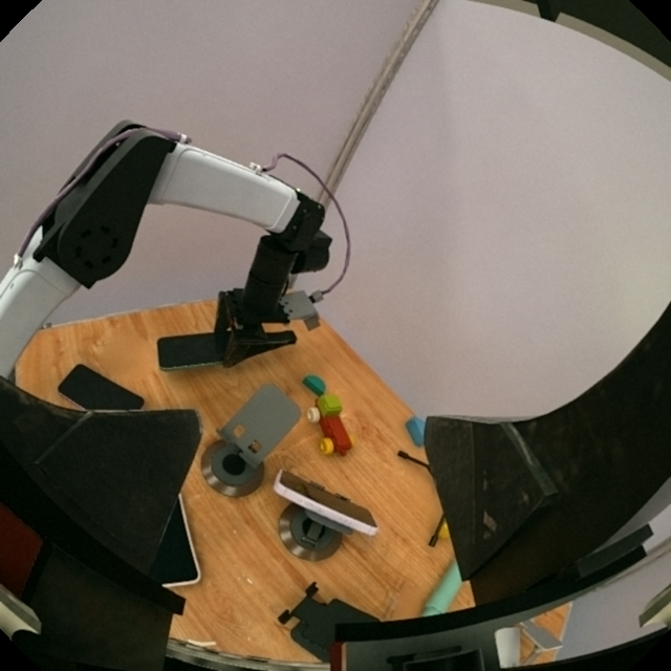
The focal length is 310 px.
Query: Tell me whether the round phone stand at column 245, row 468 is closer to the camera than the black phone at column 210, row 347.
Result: yes
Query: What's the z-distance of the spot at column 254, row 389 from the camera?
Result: Approximately 531 millimeters.
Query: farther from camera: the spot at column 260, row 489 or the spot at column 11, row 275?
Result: The spot at column 260, row 489 is further.
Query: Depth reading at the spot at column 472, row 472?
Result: 69 millimeters or so.
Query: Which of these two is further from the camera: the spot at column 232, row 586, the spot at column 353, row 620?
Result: The spot at column 232, row 586 is the more distant one.
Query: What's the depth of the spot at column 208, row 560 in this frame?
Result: Estimated at 284 millimeters.
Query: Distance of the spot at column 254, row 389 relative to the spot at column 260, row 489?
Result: Straight line: 188 millimeters.
